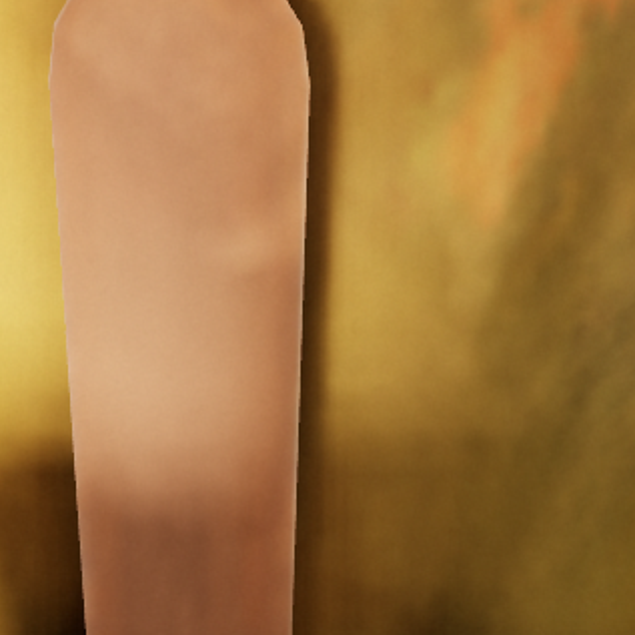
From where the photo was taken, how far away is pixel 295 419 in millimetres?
89

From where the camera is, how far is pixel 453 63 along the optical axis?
8.9cm

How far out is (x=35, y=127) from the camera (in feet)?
0.293

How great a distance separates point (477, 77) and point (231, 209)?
26 mm

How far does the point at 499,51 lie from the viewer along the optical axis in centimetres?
8.9

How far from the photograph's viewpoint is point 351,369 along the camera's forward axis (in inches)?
3.92

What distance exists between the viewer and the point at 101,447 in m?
0.083

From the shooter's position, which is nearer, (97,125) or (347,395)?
(97,125)

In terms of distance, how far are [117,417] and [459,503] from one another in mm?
39

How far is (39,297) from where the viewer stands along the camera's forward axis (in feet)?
0.312

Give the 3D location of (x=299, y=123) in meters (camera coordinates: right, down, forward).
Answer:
(-0.001, -0.014, 0.078)

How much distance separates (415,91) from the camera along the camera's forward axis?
0.090 meters

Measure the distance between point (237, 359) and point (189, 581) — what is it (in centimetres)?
1.9

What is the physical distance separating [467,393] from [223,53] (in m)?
0.043

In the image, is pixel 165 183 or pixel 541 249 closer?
pixel 165 183

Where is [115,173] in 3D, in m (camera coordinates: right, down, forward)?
(-0.014, -0.010, 0.073)
